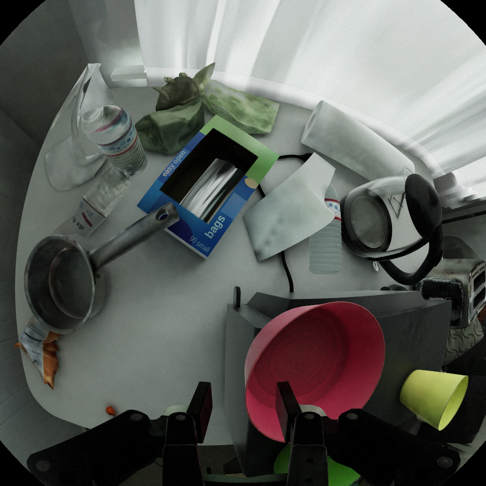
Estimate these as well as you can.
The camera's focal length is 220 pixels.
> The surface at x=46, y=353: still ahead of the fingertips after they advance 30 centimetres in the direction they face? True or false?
false
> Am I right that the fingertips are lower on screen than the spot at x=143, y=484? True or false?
False.
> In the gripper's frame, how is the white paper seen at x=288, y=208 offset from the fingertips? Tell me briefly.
Move 7.8 centimetres right, 18.7 centimetres up and 23.3 centimetres forward.
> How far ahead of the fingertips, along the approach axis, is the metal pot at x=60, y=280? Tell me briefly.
Around 18.3 centimetres to go.
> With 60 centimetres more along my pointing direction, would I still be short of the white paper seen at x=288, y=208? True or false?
false
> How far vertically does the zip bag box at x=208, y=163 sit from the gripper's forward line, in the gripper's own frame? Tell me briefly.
Moving 27.9 centimetres up aligns it.
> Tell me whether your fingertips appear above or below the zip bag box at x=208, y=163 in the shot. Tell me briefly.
The fingertips appear below the zip bag box at x=208, y=163 in the shot.
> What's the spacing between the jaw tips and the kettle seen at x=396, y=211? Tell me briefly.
32.5 centimetres in a straight line.
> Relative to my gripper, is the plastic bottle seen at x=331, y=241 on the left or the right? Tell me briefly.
Looks like right.
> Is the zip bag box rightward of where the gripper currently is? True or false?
false
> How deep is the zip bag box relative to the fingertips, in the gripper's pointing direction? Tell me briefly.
Roughly 23.7 centimetres.
